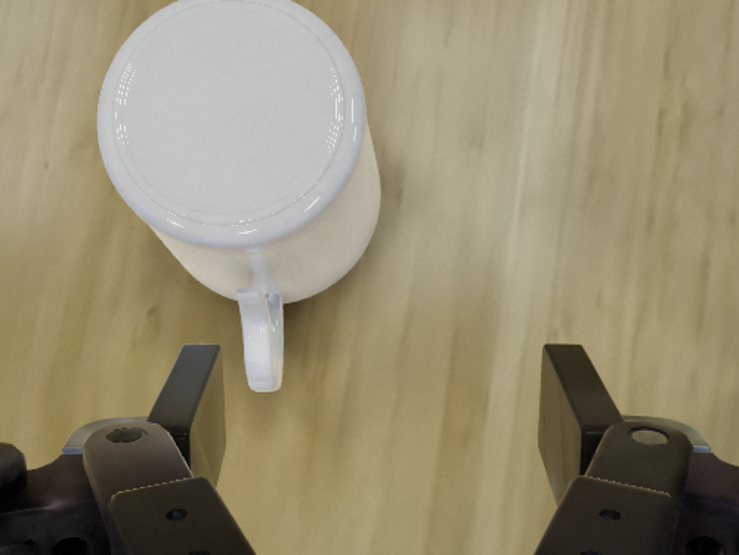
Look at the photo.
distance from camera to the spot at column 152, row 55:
23.6 cm
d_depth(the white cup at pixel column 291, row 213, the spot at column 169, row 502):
12.1 cm
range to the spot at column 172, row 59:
23.6 cm
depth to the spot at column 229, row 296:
30.5 cm
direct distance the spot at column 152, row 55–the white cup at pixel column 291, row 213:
5.3 cm
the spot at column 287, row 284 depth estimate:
28.3 cm
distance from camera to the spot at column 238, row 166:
23.1 cm
